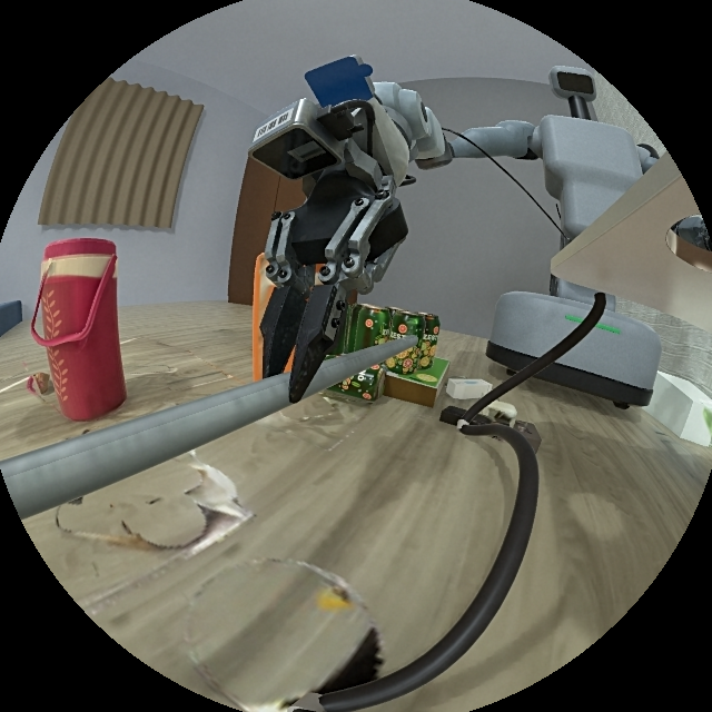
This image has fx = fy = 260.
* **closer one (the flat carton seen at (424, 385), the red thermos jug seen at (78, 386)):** The red thermos jug
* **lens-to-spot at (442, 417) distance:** 39.5 cm
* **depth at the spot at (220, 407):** 8.6 cm
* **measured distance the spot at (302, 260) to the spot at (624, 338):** 71.4 cm
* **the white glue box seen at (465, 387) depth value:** 49.6 cm
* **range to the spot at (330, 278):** 12.5 cm
